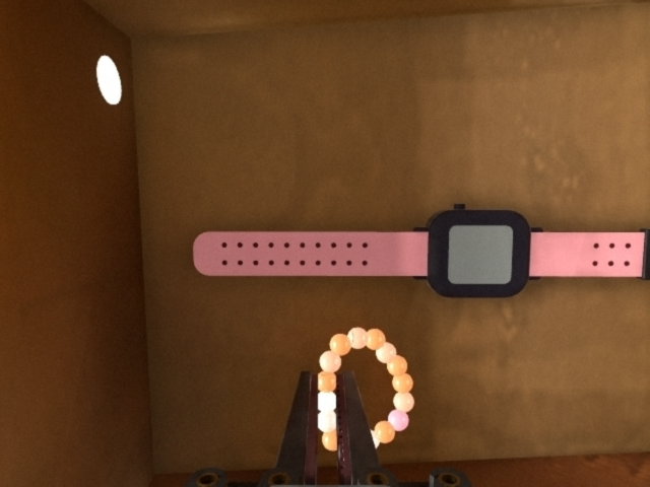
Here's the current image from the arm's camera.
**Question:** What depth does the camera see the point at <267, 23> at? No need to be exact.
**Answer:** approx. 21 centimetres

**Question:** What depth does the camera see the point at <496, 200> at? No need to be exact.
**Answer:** approx. 22 centimetres

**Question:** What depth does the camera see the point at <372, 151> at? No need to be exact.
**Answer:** approx. 22 centimetres

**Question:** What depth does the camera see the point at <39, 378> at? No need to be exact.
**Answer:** approx. 14 centimetres

